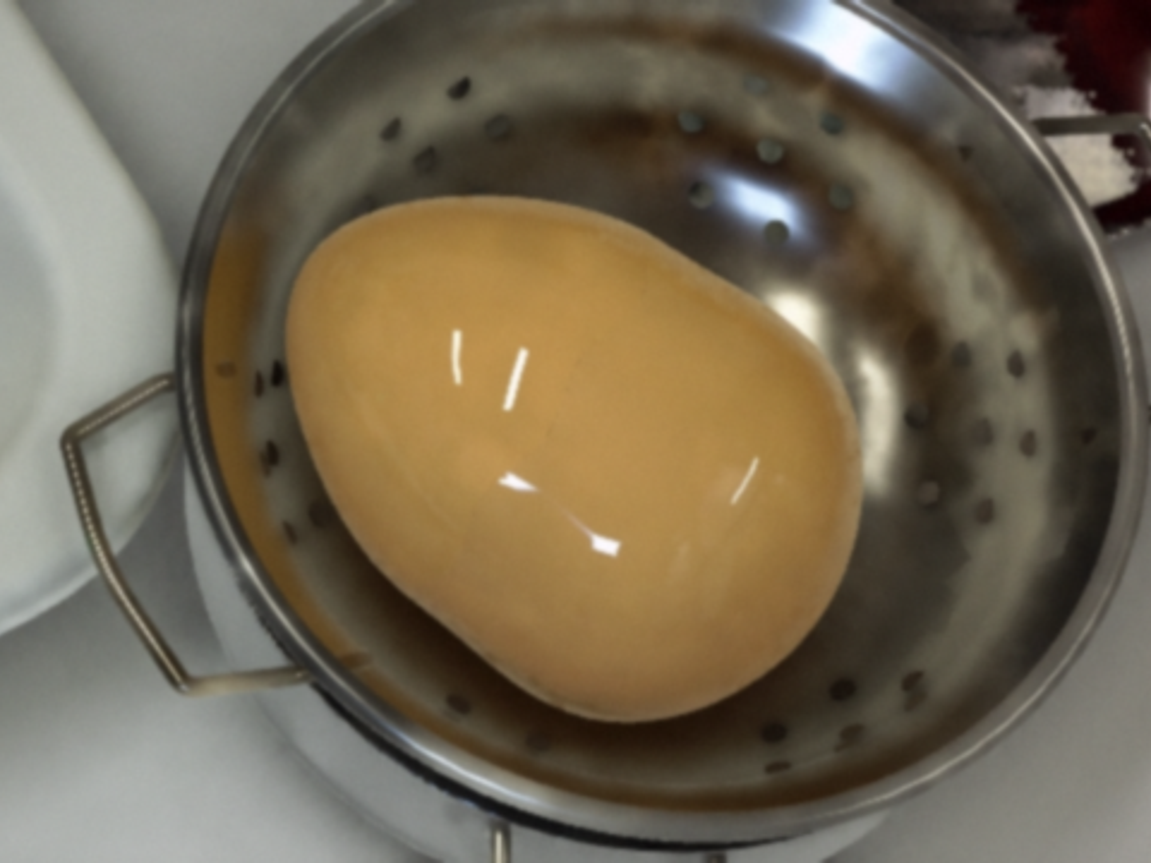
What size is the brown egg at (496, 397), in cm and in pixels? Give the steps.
Physical size ≈ 6.2 cm
Edge pixels: (302, 268), (822, 614)
Apparent size = √((822 − 302)² + (614 − 268)²) = 625 px
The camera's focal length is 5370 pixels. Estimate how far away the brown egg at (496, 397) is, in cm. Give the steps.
Depth = focal length × physical size ÷ apparent size = 5370 × 6.2 ÷ 625 = 53.3 cm
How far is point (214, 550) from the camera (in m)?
0.552
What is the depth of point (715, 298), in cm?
53.5
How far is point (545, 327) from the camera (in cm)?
52.5
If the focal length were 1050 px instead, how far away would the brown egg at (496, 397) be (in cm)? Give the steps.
Depth = focal length × physical size ÷ apparent size = 1050 × 6.2 ÷ 625 = 10.4 cm
